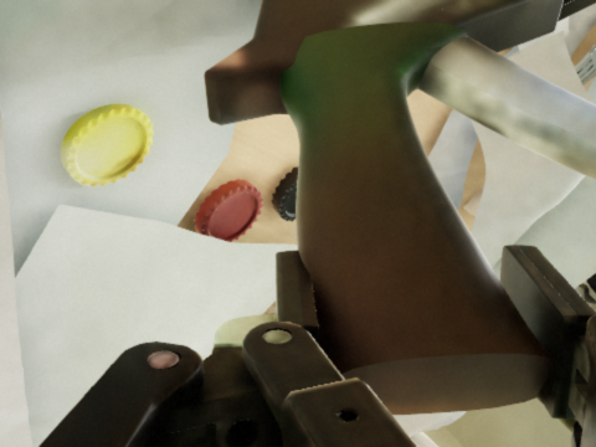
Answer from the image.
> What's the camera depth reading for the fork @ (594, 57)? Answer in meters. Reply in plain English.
Seen from the camera, the fork @ (594, 57) lies at a depth of 0.409m.
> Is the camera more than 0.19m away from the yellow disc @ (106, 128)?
yes
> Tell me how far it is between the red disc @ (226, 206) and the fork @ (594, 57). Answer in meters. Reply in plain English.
The 3D distance between the red disc @ (226, 206) and the fork @ (594, 57) comes to 0.230m.
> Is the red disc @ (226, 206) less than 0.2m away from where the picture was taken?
no
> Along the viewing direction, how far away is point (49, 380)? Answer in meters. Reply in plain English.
The distance between the lens and point (49, 380) is 0.294m.
